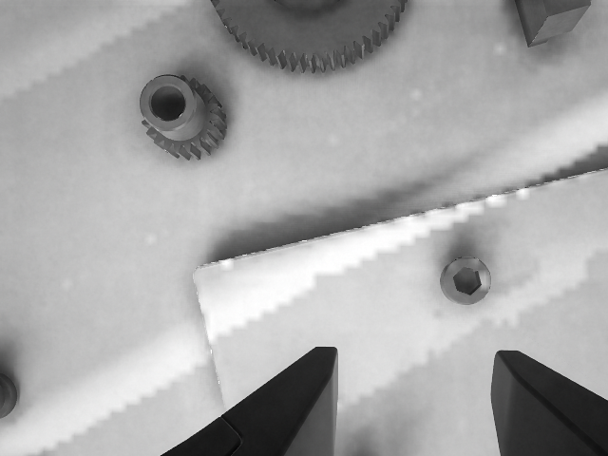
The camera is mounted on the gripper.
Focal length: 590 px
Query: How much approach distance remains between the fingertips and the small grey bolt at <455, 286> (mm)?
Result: Moving straight along its axis, the tool tip reaches the level of the small grey bolt at <455, 286> after 50 mm.
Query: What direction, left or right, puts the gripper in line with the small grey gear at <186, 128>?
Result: Compared with the jaws, the small grey gear at <186, 128> is off to the left.
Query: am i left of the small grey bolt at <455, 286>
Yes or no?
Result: Yes
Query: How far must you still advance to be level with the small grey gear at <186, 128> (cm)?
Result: Projected onto the approach axis, the distance from the fingertips to the small grey gear at <186, 128> comes to 7.7 cm.
